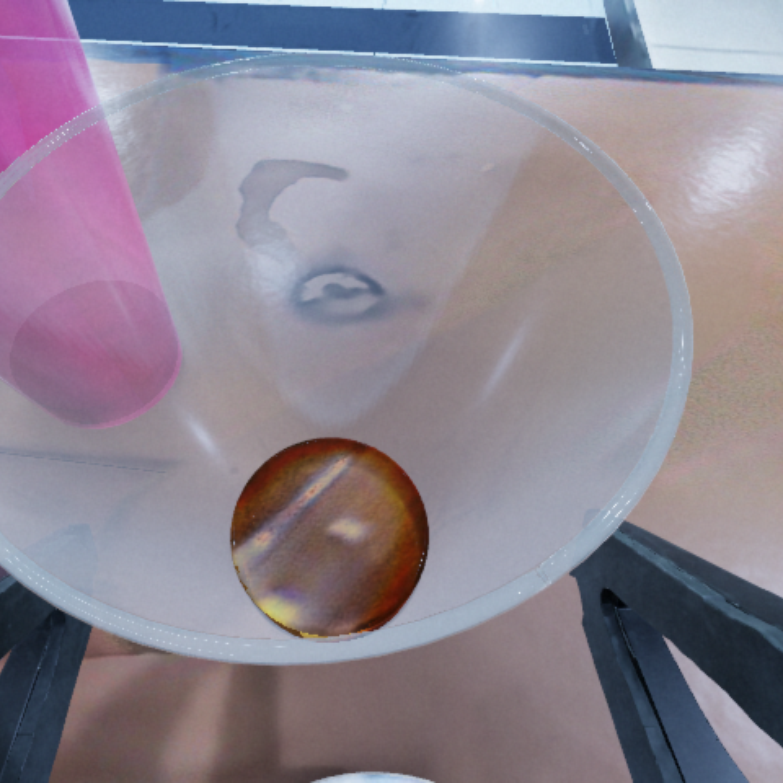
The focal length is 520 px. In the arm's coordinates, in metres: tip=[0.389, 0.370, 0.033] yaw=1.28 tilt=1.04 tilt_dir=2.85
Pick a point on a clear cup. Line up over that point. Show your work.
Clear cup: at (462, 359)
Where the gripper would land: (336, 594)
Offset right in the picture: about 0.030 m
Offset up in the picture: about 0.038 m
Picture right, in the arm's axes = (cos(yaw), sin(yaw)) = (cos(1.28), sin(1.28)) = (0.287, 0.958)
Picture up, in the arm's axes = (-sin(yaw), cos(yaw)) = (-0.958, 0.287)
Move = offset right * picture right + offset up * picture up = 0.030 * (0.287, 0.958) + 0.038 * (-0.958, 0.287) = (-0.028, 0.040) m
New position = tip + move = (0.389, 0.370) + (-0.028, 0.040) = (0.361, 0.410) m
Distance to move = sqrt((-0.028)^2 + 0.040^2) = 0.049 m
Lined up already (within 0.02 m)? 0.049 >= 0.02, so no
